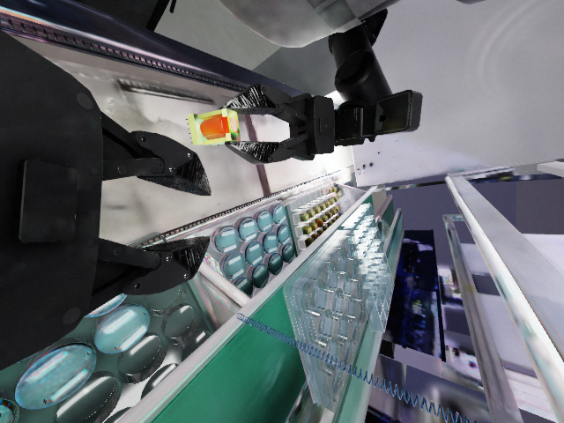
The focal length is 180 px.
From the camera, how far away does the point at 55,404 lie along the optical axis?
0.705 feet

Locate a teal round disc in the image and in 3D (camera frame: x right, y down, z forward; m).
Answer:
[58, 375], at (-0.264, 0.194, 0.218)

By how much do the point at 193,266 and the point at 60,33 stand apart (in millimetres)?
416

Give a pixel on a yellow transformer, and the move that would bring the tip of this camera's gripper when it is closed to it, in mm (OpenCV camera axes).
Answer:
(221,132), offset (11, -92, 12)

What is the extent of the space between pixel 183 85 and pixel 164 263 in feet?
1.83

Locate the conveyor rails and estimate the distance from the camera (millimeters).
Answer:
[90,21], 282 millimeters

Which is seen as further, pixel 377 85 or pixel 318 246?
pixel 318 246

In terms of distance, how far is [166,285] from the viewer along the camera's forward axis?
0.375 ft

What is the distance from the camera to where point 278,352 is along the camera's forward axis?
0.30 meters

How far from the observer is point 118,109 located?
0.39m

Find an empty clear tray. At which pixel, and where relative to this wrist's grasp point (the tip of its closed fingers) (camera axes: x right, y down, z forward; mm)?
(374,302), offset (348, 260, 344)

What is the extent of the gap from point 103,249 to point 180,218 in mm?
432

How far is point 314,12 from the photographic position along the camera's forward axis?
174 millimetres

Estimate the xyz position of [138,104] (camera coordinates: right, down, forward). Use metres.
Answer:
(-0.323, -0.241, 0.416)

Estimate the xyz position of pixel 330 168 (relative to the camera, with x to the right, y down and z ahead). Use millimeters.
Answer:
(304, -266, 1147)

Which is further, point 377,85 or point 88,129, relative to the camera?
point 377,85

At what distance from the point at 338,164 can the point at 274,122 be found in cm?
66.5

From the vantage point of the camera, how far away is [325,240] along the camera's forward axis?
0.46m

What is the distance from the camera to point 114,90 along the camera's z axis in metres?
0.38

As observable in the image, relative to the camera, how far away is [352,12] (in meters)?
0.18

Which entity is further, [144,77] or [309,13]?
[144,77]
